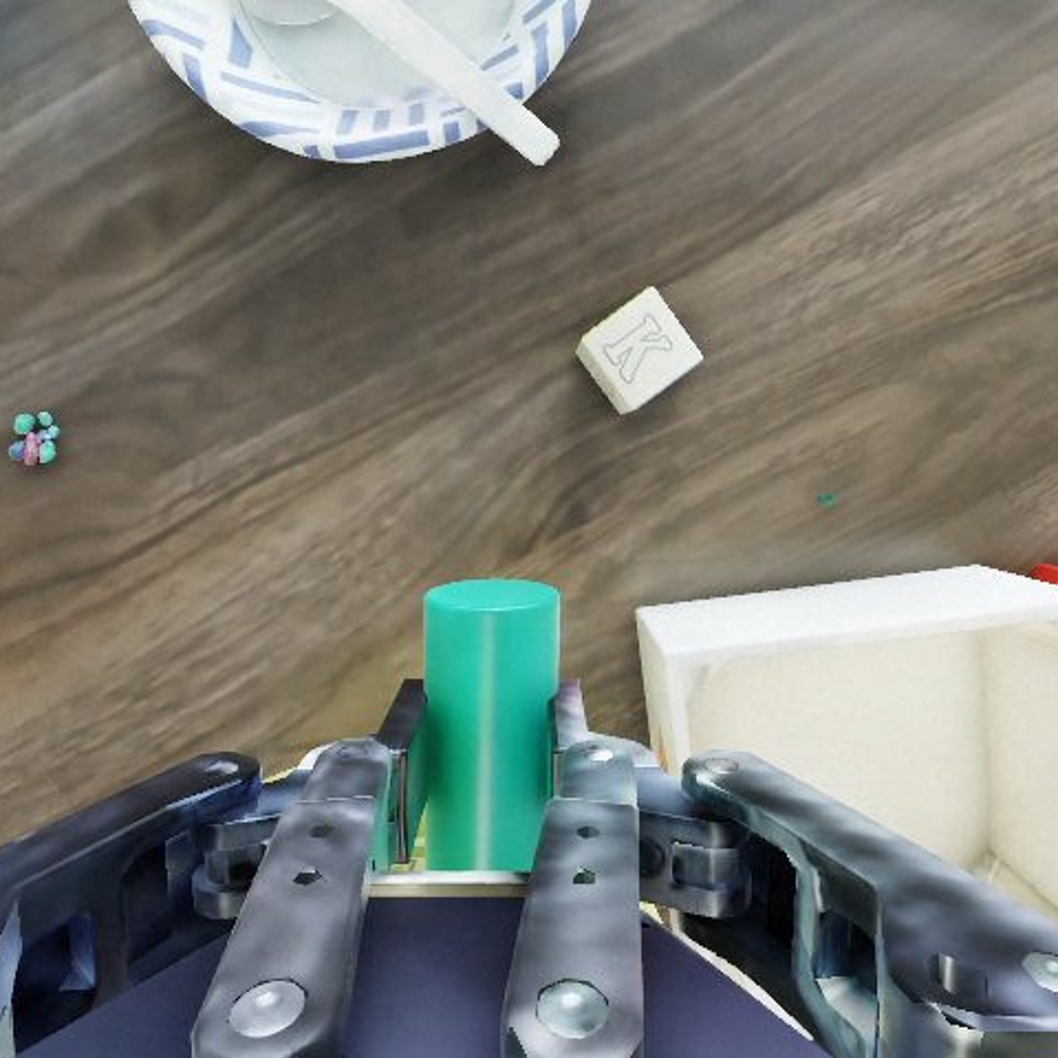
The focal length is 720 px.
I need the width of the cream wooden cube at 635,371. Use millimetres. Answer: 35mm
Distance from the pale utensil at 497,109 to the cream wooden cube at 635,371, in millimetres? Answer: 88mm
